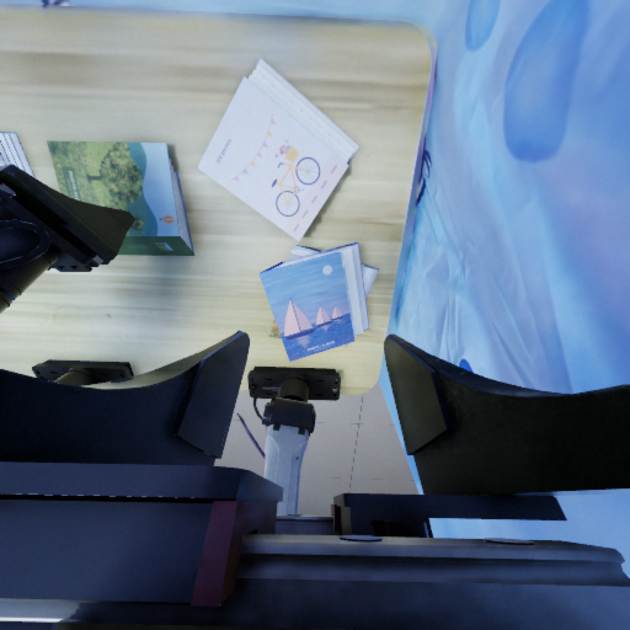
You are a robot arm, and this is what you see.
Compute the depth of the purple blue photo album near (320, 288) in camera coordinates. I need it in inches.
15.4 in
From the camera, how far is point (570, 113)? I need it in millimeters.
135 mm
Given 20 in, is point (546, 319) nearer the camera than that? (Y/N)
Y
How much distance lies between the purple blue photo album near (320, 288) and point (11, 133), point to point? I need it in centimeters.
52.1 cm
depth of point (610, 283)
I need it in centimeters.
12.3 cm
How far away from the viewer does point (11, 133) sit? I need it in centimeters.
35.5 cm
